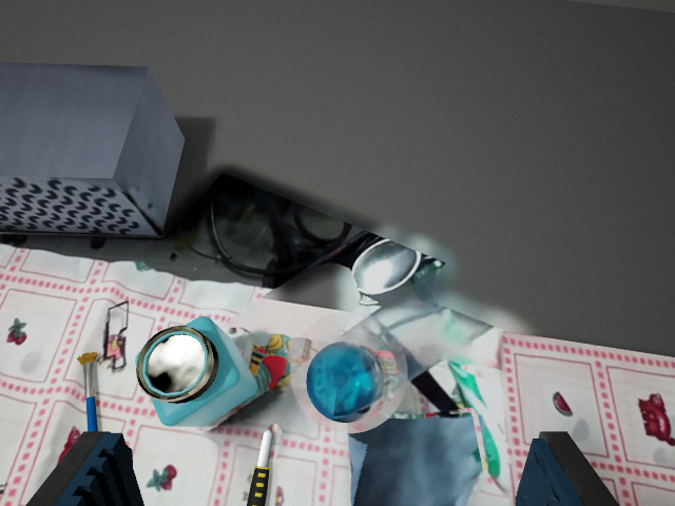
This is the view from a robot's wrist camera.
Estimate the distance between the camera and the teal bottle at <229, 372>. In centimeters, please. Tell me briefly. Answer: 23.9 cm, roughly.
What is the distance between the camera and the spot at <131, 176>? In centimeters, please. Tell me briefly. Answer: Around 30.9 cm.
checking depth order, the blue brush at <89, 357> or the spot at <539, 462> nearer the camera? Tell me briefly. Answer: The spot at <539, 462> is the nearer one.
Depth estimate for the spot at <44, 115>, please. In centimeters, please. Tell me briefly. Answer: Looks like 30.8 cm.
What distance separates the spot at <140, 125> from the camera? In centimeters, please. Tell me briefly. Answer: 32.2 cm from the camera.
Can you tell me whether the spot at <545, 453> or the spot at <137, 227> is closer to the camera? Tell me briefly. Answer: The spot at <545, 453> is the nearer one.
